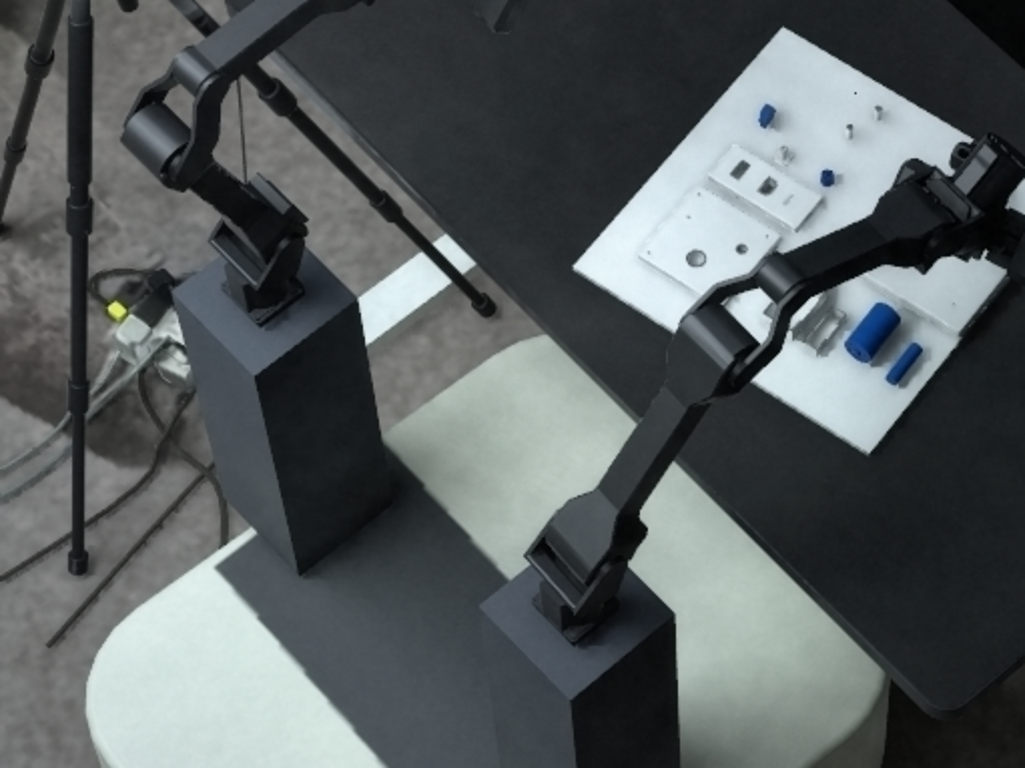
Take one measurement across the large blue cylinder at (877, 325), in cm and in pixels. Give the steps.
Physical span ≈ 6.6 cm
Opposite edges: (853, 356), (892, 307)
Span in pixels = sqrt((892 - 853)^2 + (356 - 307)^2) = 63 px
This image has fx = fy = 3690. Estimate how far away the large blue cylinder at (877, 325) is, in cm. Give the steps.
Depth = focal length * physical span / span in pixels = 3690 * 6.6 / 63 = 386.6 cm
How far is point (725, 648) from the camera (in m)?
4.192
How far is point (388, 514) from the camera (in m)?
4.282
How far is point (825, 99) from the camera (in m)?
4.022
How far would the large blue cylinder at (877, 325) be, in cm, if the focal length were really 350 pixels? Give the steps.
Depth = focal length * physical span / span in pixels = 350 * 6.6 / 63 = 36.7 cm
